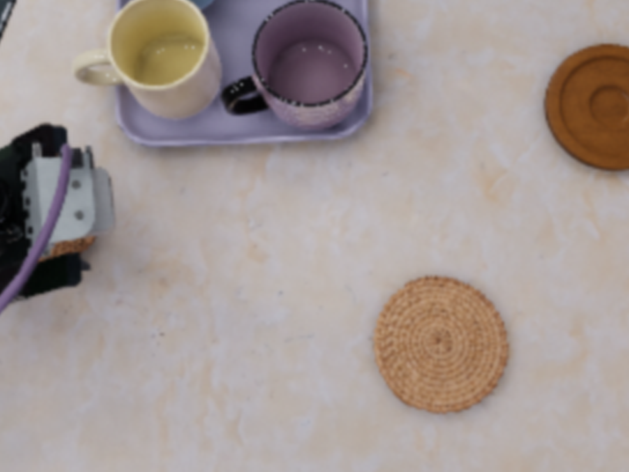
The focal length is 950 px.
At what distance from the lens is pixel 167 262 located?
0.807m

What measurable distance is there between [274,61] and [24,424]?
36.3 cm

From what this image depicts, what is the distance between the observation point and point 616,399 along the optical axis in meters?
0.785

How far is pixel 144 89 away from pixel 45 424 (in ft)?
0.936

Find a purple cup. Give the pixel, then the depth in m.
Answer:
(308, 72), 0.818 m

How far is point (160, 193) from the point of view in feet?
2.677

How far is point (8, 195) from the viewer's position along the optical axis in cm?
62.1

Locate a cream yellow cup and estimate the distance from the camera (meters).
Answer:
(149, 28), 0.789 meters

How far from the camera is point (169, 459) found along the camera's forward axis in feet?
2.577

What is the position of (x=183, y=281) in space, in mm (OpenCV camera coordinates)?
(-110, 36, 805)

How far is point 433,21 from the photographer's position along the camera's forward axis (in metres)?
0.832

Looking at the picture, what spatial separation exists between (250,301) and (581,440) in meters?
0.283

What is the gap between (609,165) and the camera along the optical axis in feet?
2.622

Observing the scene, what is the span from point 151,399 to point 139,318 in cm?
6.5

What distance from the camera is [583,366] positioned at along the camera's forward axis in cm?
78.9

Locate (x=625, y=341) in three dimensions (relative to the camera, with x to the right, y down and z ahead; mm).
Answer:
(249, 82, 791)

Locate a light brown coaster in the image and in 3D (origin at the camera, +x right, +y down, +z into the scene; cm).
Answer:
(445, 325), at (10.5, 7.0, 78.9)
